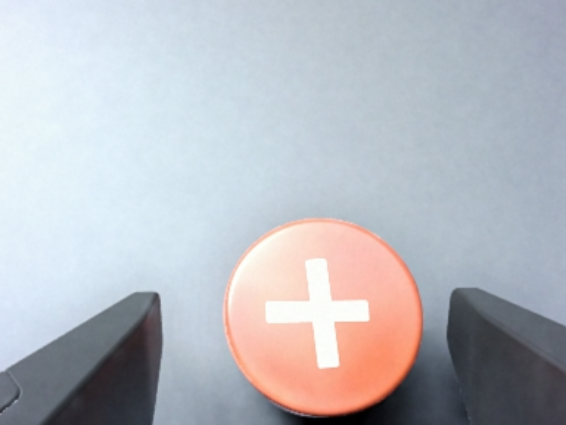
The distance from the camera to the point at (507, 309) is 9.7cm.
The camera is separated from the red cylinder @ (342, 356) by 9.3cm.
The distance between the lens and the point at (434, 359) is 12.6cm.
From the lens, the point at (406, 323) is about 9.5cm away.
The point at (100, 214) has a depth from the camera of 13.3cm.
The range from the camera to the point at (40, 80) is 14.1cm.
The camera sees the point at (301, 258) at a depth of 9.7cm.
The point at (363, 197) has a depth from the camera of 13.5cm.
